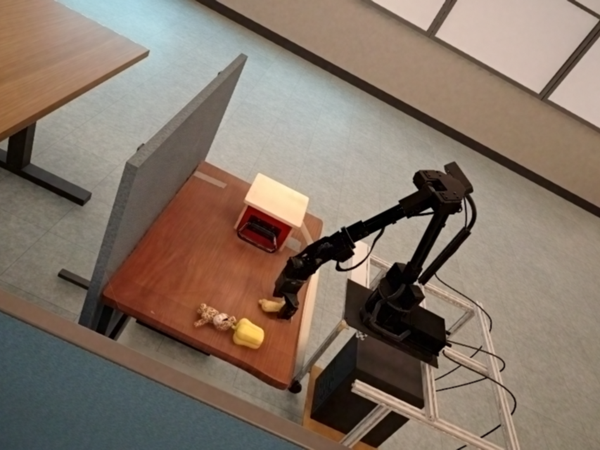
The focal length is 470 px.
Estimate the camera's range to the spot at column 3, row 47. Give it in feet.
=> 4.3
Depth reading at the drawer box near column 269, row 195, in feet?
=> 3.9
Is it more than 7.2 ft from the camera to the spot at column 98, row 82? Write 1 for yes and 0 for no.
=> 0
Work out how far the drawer box near column 269, row 195 is from the spot at column 158, row 239. Give it in feet.
=> 1.0
